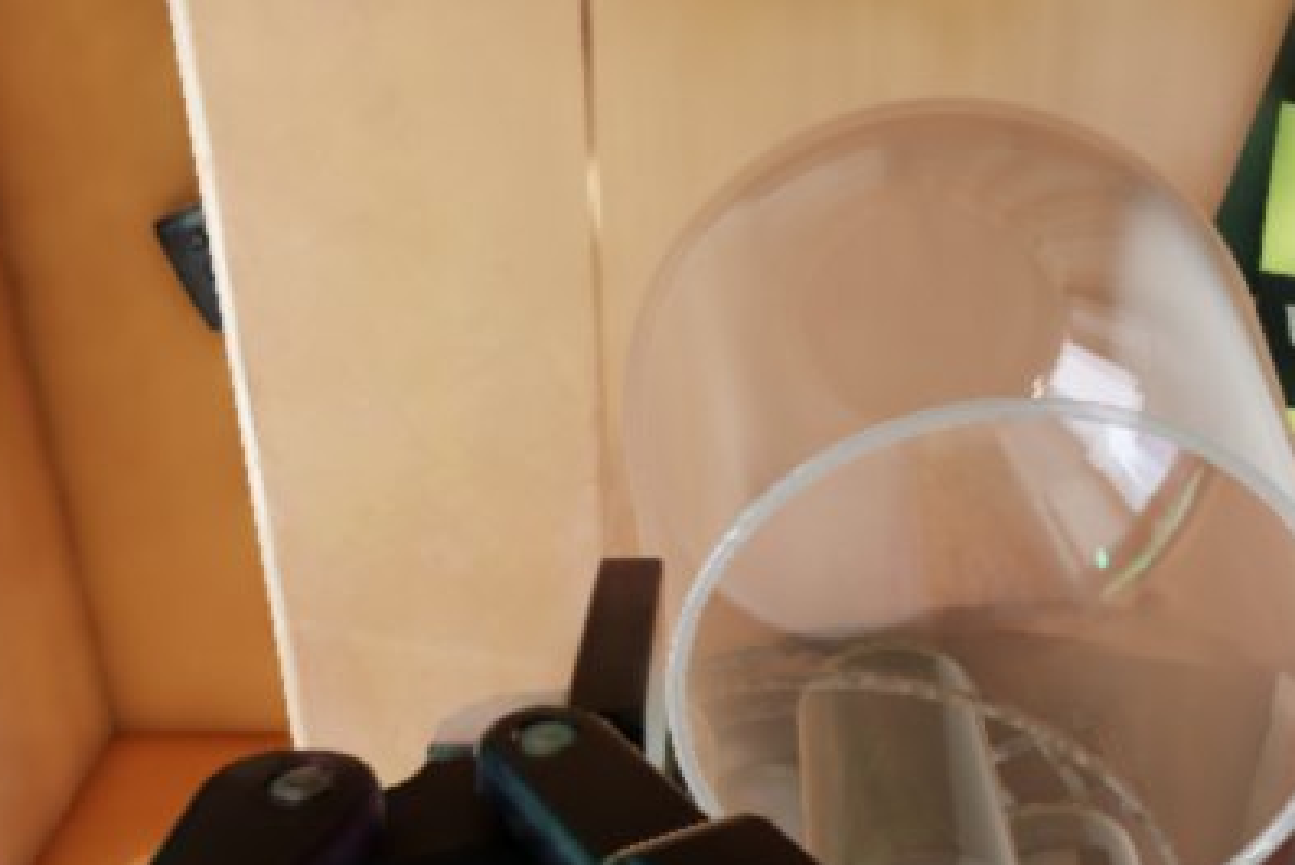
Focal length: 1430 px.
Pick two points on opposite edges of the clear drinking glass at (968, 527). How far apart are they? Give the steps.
Actual span ~ 6.9 cm
Endpoints: (665, 628), (1291, 421)
Apparent span = sqrt((1291 - 665)**2 + (628 - 421)**2) = 659 px
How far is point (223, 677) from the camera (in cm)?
66.5
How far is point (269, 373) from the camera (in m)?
0.324
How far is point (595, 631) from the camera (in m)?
0.139
